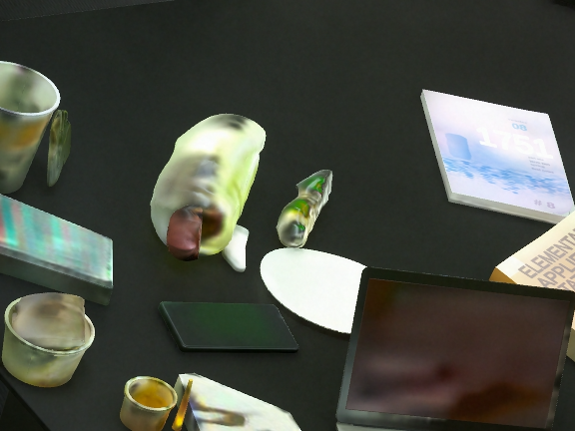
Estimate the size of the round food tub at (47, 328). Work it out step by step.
True size ≈ 12.1 cm
Edges: (45, 386), (51, 292)
Apparent size = √((51 - 45)² + (386 - 292)²) = 94 px
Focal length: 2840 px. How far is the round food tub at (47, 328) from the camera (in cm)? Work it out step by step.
Depth = focal length · true size / apparent size = 2840 · 12.1 / 94 = 365.6 cm
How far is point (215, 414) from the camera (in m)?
3.542
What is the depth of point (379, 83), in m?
4.408
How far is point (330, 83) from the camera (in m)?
4.360
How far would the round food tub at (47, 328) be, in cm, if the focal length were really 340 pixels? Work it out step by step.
Depth = focal length · true size / apparent size = 340 · 12.1 / 94 = 43.8 cm
